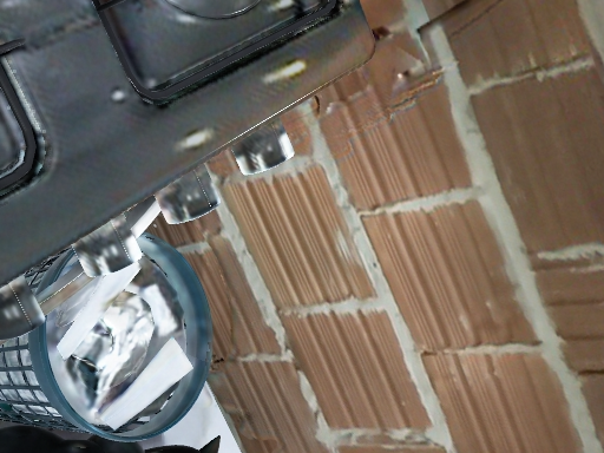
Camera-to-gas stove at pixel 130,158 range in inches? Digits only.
19.6

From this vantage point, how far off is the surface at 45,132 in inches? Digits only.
18.4

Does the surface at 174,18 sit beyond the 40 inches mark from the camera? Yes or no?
no

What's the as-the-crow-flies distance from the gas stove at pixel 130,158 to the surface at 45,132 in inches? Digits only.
1.8

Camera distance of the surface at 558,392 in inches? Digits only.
50.1

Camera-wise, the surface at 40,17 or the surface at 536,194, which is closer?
surface at 40,17

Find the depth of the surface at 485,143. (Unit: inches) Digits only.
46.1

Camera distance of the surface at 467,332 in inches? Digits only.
51.6

